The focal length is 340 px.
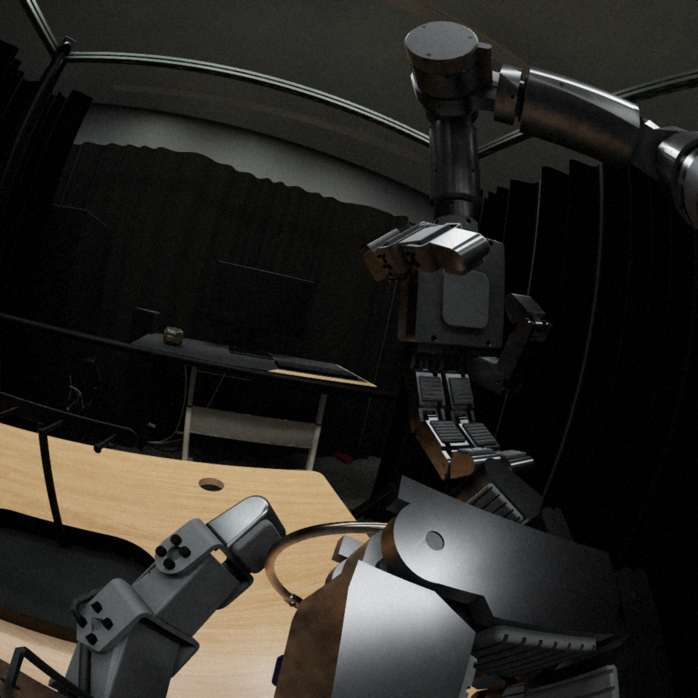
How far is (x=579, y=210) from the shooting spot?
101.7 cm

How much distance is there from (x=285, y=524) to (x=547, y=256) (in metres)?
1.29

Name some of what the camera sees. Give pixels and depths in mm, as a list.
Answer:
- shiny metal ring (347, 527): 90 mm

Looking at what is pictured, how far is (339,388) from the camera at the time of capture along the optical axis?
4.829 feet

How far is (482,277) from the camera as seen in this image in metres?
0.28

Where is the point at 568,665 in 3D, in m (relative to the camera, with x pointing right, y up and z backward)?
(0.041, -0.060, -0.034)

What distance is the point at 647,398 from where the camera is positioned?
0.75 metres

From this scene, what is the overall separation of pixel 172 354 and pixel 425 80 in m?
1.16

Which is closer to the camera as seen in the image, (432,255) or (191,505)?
(432,255)

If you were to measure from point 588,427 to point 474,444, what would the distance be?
3.282 ft

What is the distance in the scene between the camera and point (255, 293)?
5.884ft

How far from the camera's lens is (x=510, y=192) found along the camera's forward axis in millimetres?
1368

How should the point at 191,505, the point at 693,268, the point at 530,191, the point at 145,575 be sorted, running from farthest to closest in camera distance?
the point at 530,191, the point at 693,268, the point at 191,505, the point at 145,575

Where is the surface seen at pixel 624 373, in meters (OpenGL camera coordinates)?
(0.865, -0.078, -0.822)

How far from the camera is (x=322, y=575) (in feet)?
1.30

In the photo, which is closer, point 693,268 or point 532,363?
point 532,363

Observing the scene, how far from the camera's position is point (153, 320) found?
1674 mm

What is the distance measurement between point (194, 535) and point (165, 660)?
2.06 inches
